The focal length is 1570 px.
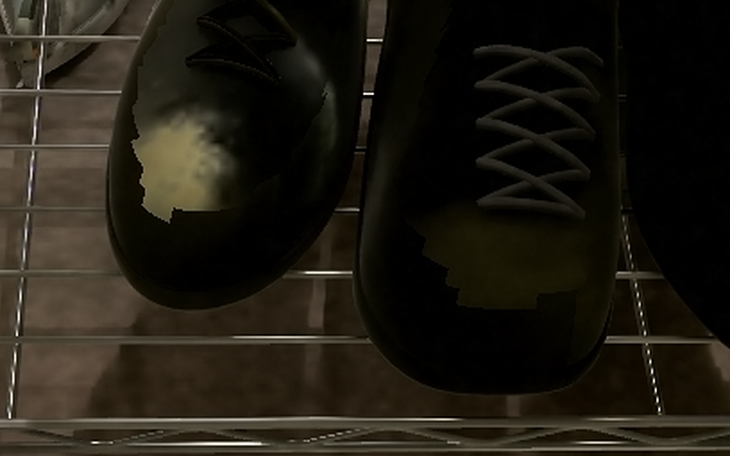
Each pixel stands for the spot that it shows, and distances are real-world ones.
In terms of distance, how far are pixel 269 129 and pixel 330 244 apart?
0.793 ft

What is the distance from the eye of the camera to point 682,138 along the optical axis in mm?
595

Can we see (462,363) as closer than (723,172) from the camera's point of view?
Yes

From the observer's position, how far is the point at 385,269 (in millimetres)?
543

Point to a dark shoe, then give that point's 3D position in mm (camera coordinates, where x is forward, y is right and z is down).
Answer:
[229, 20], at (584, -50, -78)

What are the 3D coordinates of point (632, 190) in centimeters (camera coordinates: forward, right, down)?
(63.6, 10.8, -1.5)

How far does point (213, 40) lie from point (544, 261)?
155 millimetres

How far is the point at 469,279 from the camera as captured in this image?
1.702ft

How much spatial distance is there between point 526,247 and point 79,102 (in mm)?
396

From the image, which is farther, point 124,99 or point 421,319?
point 124,99

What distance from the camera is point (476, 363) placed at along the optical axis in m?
0.529

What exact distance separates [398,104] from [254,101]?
0.057 meters

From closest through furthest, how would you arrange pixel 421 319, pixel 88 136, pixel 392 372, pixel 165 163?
pixel 421 319 < pixel 165 163 < pixel 392 372 < pixel 88 136

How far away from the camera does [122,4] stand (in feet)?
2.885

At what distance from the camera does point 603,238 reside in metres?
0.531

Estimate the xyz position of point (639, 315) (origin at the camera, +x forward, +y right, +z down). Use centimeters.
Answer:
(62.0, 10.8, 3.4)

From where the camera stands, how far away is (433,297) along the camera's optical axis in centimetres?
52.3

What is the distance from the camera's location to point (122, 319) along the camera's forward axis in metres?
0.777
